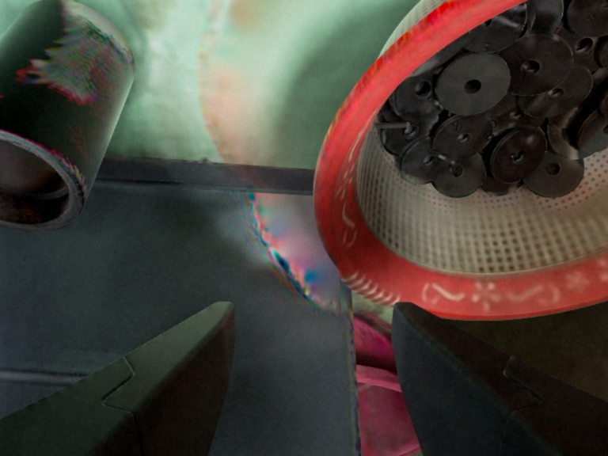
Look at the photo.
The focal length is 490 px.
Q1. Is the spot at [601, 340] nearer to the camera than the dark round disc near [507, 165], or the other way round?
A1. The dark round disc near [507, 165].

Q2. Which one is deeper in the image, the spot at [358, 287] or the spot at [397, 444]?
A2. The spot at [397, 444].

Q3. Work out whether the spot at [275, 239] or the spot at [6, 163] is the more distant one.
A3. The spot at [275, 239].

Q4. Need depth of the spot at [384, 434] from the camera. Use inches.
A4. 19.4 inches.

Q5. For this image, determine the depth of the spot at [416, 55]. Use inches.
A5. 5.4 inches.

